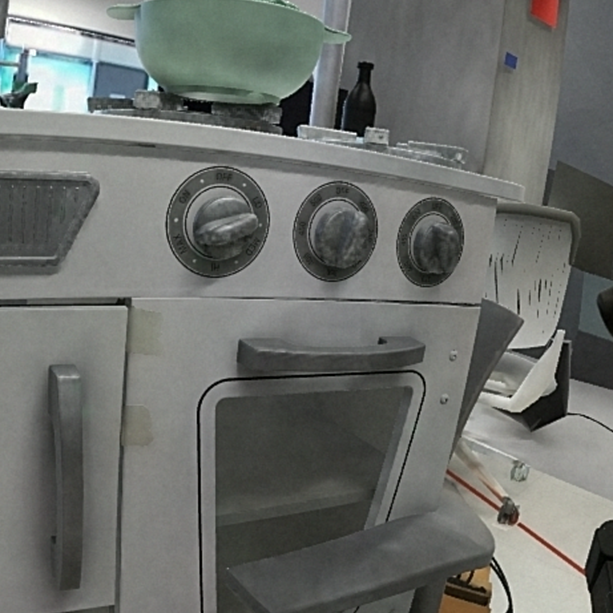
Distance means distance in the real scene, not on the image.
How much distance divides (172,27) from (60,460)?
0.241 metres

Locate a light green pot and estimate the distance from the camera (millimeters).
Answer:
(247, 32), 340 millimeters

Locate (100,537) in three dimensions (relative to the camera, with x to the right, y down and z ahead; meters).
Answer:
(-0.115, 0.128, 0.334)

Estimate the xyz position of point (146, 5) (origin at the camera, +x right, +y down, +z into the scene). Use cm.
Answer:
(-8.9, -17.9, 35.0)

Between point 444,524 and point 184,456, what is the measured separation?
0.677 ft

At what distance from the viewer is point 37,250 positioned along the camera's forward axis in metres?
0.286

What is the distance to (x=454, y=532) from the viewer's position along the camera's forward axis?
434 mm

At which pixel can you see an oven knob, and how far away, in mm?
[331,244], 365 mm

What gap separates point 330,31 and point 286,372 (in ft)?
0.702

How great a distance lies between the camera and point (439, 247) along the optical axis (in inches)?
15.93

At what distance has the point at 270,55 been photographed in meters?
0.352

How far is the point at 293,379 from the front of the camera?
1.256 feet

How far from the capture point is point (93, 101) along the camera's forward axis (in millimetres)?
417

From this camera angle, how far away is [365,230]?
0.359 m

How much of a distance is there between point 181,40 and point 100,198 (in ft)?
0.364

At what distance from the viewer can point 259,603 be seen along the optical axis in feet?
1.034
